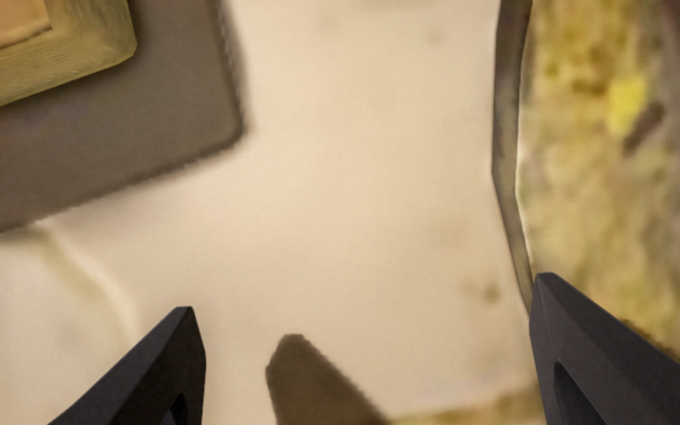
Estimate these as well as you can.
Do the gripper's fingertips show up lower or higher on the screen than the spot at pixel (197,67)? The gripper's fingertips are lower in the image.
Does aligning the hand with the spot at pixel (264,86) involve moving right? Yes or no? no
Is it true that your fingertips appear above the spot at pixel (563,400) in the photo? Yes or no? Yes.
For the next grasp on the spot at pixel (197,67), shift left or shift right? The spot at pixel (197,67)? left.
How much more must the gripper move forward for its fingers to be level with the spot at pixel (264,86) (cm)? Around 4.2 cm to go.
